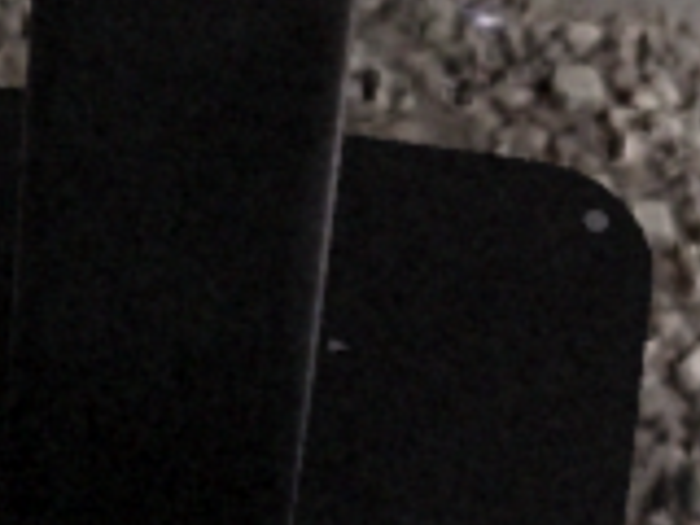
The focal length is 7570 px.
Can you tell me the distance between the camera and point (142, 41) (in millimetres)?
3310

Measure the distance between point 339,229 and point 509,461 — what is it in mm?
159

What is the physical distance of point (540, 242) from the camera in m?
3.823

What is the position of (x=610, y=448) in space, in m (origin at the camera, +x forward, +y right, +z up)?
(3.758, 0.129, -0.092)

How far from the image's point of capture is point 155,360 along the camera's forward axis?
3.518 m

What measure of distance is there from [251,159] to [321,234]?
0.074m

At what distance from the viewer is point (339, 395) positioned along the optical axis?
147.61 inches

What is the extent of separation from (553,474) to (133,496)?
0.241 meters

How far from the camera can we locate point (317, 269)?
3.456m

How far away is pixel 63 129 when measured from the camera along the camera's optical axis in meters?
3.372

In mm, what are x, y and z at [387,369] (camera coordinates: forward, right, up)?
(3774, 19, -53)

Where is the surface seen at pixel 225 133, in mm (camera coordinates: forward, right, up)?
(3360, -55, 57)

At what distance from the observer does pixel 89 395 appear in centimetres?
355.0

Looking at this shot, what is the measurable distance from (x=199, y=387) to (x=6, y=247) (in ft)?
0.962

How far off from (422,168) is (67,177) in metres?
0.470

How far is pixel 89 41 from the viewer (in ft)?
10.874

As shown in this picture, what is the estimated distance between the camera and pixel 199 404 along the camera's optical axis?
3.545m
